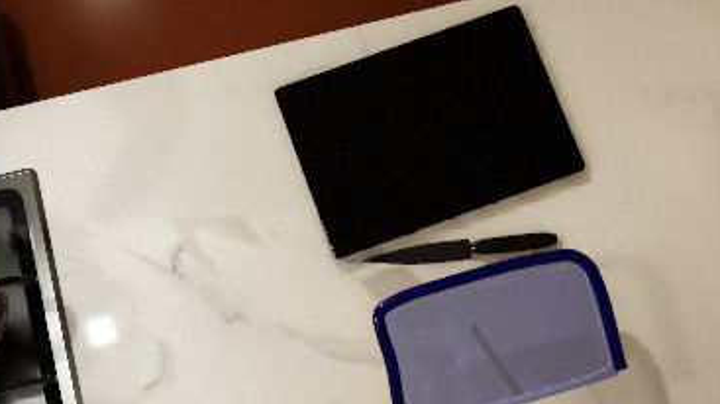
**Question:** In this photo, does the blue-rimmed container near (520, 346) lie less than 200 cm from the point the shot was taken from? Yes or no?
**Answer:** yes

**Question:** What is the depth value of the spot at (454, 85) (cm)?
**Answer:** 120.5 cm

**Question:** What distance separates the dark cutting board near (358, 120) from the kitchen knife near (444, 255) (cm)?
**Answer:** 19.9 cm

